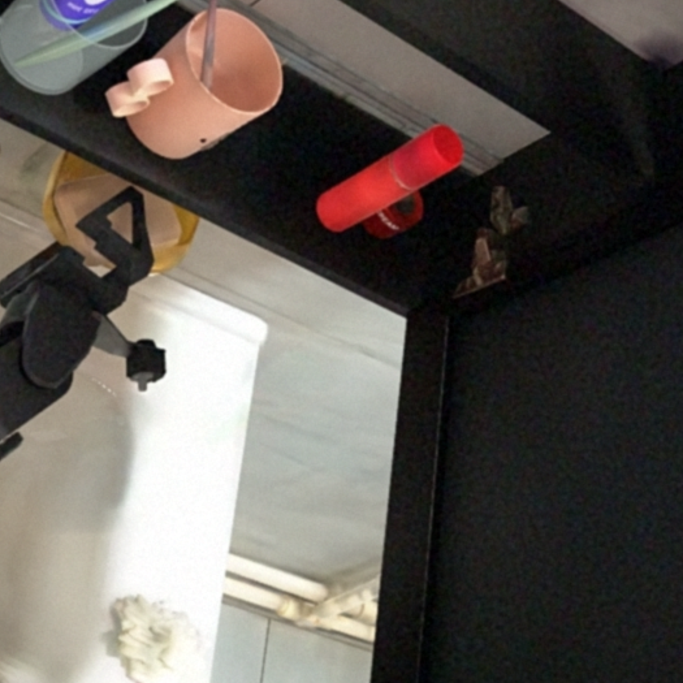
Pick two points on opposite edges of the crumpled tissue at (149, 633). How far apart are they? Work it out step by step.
Real span ~ 8.5 cm
Edges: (121, 599), (180, 671)
Span in the image = sqrt((180 - 121)**2 + (671 - 599)**2) = 93 px
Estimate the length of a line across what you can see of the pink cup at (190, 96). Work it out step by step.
Real span ~ 12.3 cm
Edges: (139, 139), (265, 35)
Span in the image = sqrt((265 - 139)**2 + (139 - 35)**2) = 163 px
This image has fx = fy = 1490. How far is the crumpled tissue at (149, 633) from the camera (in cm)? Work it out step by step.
Depth = focal length * real span / span in the image = 1490 * 8.5 / 93 = 136.2 cm
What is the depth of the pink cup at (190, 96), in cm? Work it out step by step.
Depth = focal length * real span / span in the image = 1490 * 12.3 / 163 = 112.4 cm
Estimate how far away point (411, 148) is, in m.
1.139
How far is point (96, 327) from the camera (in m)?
1.172
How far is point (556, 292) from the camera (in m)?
1.118
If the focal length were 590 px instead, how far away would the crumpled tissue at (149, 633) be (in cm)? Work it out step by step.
Depth = focal length * real span / span in the image = 590 * 8.5 / 93 = 53.9 cm
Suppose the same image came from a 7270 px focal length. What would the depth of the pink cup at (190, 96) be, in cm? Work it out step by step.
Depth = focal length * real span / span in the image = 7270 * 12.3 / 163 = 548.6 cm
